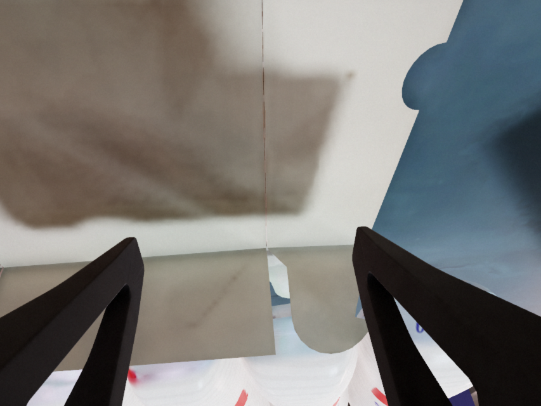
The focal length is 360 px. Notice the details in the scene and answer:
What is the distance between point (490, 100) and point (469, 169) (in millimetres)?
40

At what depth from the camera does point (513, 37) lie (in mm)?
121

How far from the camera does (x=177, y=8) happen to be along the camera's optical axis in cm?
8.9

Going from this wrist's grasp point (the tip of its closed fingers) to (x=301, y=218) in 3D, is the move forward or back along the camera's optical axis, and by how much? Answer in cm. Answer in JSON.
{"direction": "forward", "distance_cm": 4.9}

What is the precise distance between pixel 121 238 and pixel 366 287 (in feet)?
0.378

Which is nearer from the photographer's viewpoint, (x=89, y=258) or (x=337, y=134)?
(x=337, y=134)

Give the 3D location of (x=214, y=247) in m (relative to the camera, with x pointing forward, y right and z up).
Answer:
(0.180, -0.028, -0.023)

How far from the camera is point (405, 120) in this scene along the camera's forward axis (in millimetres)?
124

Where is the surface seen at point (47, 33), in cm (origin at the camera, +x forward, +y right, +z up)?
(9.0, -5.8, 4.4)

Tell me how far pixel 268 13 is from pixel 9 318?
89mm

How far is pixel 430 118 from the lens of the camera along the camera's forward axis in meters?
0.145

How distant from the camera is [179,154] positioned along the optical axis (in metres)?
0.128

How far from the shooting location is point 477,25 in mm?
116

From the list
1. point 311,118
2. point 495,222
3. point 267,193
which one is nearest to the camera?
point 311,118

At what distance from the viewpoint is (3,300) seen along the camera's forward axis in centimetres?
16.8

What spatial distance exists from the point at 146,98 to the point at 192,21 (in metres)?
0.028

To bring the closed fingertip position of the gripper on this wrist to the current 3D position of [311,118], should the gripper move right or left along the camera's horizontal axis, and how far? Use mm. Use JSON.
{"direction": "right", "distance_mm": 21}

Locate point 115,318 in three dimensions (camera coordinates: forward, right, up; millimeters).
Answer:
(99, -44, -32)

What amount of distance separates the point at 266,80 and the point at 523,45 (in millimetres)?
88

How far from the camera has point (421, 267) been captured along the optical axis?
8.3 cm

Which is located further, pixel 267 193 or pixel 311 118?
pixel 267 193

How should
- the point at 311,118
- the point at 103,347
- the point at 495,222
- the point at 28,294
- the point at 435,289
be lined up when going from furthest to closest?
the point at 495,222 → the point at 28,294 → the point at 311,118 → the point at 103,347 → the point at 435,289

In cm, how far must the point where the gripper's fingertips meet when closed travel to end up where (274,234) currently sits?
5.9

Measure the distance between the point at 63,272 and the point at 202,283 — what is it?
71mm

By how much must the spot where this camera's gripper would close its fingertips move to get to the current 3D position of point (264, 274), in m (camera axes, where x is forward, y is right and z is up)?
(0.059, 0.004, -0.021)

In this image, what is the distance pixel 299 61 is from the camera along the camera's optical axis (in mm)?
103

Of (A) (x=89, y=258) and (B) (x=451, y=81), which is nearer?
(B) (x=451, y=81)
